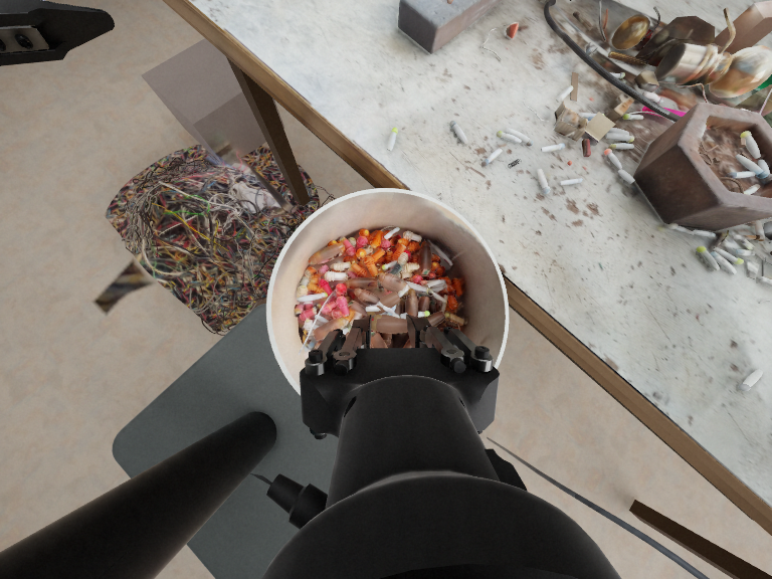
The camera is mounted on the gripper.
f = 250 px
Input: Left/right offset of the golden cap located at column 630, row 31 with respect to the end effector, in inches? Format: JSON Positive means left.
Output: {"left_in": -10.9}
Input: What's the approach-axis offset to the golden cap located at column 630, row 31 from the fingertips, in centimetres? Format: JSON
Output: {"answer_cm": 10.6}
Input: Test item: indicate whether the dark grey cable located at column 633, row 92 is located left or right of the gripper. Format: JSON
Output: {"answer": "right"}
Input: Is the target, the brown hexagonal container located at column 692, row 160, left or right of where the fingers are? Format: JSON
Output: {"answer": "right"}
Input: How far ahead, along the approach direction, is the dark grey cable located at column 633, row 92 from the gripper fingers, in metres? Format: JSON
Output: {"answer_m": 0.077}
